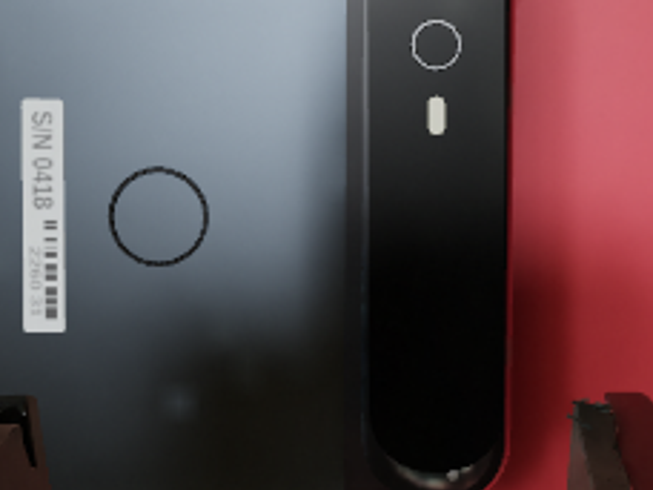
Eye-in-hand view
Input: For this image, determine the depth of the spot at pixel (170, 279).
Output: Around 22.0 cm.
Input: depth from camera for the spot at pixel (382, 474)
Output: Around 22.0 cm.
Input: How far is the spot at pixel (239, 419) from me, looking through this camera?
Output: Around 22.1 cm.
